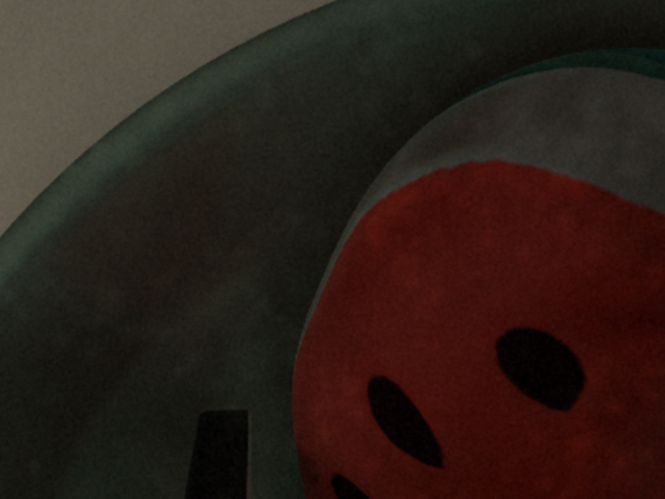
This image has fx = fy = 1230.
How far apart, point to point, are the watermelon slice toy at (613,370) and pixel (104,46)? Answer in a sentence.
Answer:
From the watermelon slice toy at (613,370) to pixel (104,46) it is 12.8 cm.
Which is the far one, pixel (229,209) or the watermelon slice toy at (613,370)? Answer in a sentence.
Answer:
Of pixel (229,209) and the watermelon slice toy at (613,370), the one sitting further away is pixel (229,209).
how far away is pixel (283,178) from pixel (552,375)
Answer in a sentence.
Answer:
The estimated distance from pixel (283,178) to pixel (552,375) is 4.3 cm.
